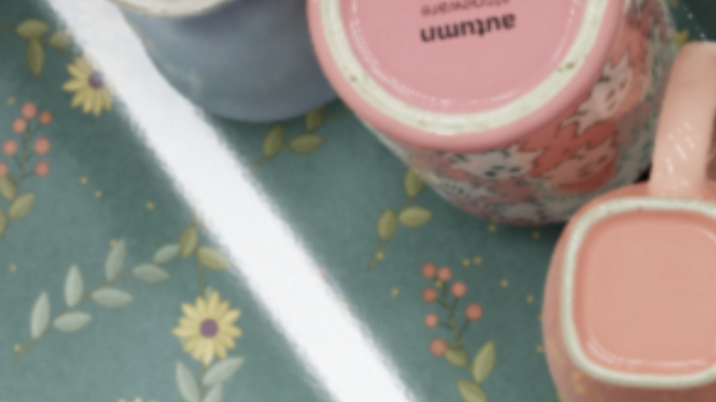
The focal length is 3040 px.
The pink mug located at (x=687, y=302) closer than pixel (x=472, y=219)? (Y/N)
Y

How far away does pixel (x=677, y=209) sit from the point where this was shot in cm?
79.6 centimetres

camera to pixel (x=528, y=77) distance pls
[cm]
79.7 centimetres

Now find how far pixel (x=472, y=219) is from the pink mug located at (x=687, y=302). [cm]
13.2 centimetres

